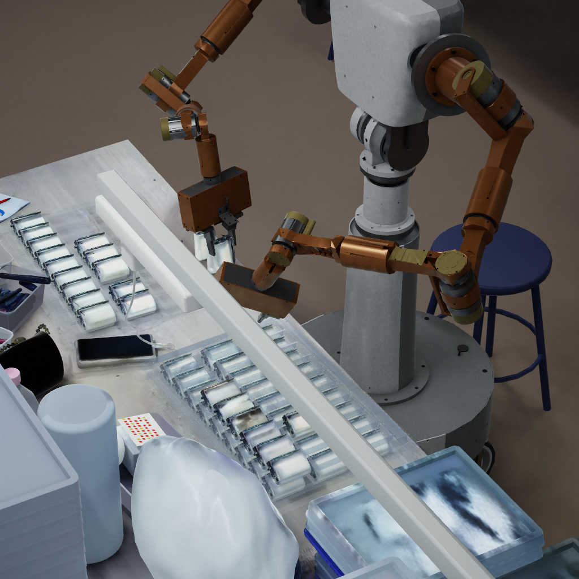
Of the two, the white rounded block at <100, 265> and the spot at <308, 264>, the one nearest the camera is the white rounded block at <100, 265>.
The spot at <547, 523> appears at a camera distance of 4.09 m.
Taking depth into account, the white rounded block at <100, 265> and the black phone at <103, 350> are 0.29 m apart.
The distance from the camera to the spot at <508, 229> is 4.31 m.
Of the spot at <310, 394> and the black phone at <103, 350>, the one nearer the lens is the spot at <310, 394>.
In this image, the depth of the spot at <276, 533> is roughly 2.72 m.
